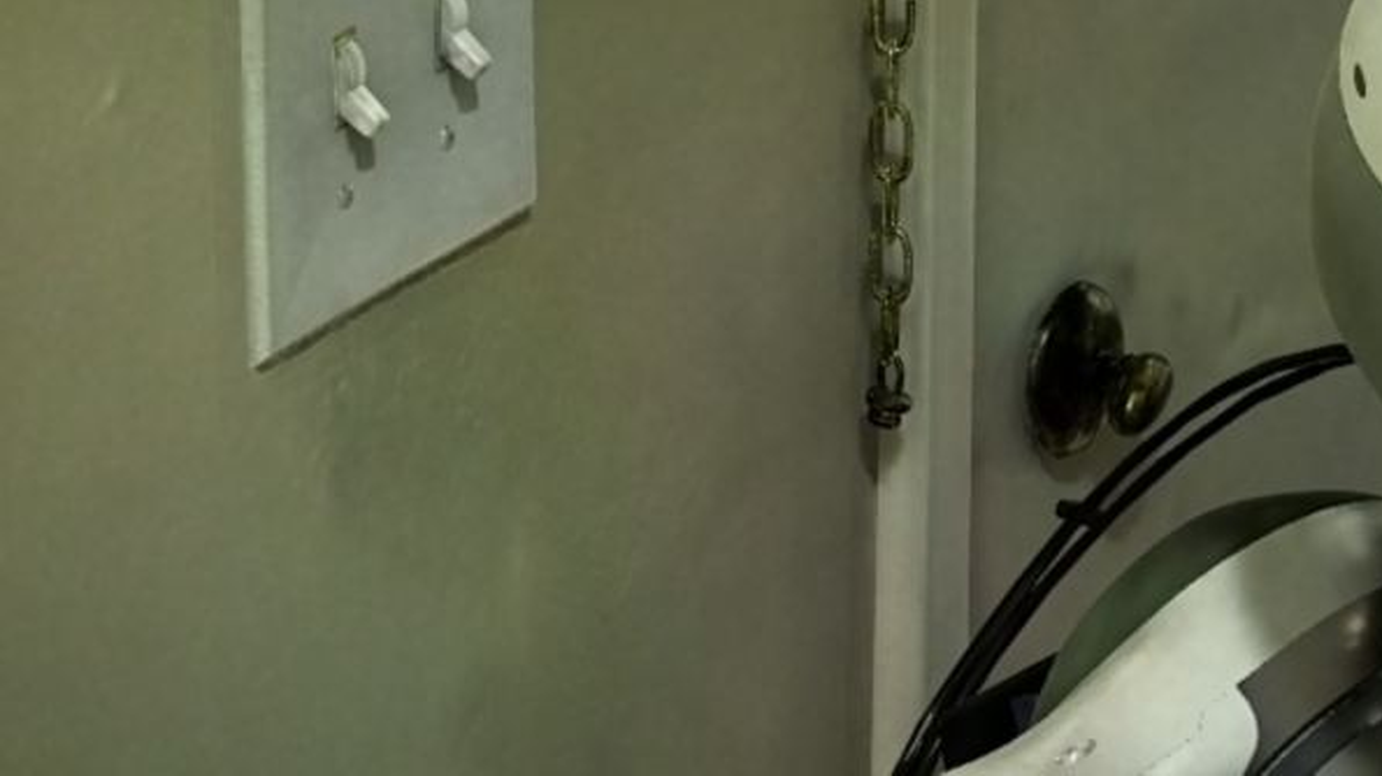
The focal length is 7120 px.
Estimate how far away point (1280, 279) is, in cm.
227.9
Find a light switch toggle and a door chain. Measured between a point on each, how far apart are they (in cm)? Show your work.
Light switch toggle: at (363, 101), depth: about 175.5 cm
Door chain: at (893, 400), depth: about 201.6 cm
Gap across the image: about 15.3 cm
Depth gap = 201.6 - 175.5 = 26.1 cm
Straight-line distance = sqrt(gap across the image^2 + depth gap^2) = sqrt(15.3^2 + 26.1^2) = 30.3 cm
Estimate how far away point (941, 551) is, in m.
2.067
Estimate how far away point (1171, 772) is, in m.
1.737
